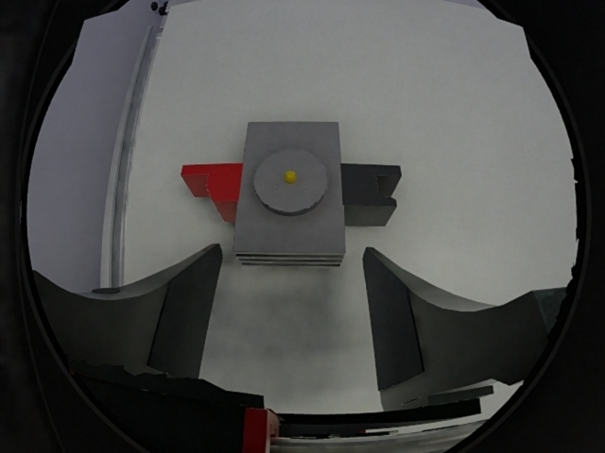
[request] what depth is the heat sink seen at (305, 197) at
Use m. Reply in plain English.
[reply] Depth: 0.14 m.
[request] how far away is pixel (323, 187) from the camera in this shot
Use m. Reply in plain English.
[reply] Looks like 0.15 m.
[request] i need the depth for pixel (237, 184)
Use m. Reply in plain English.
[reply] 0.15 m.
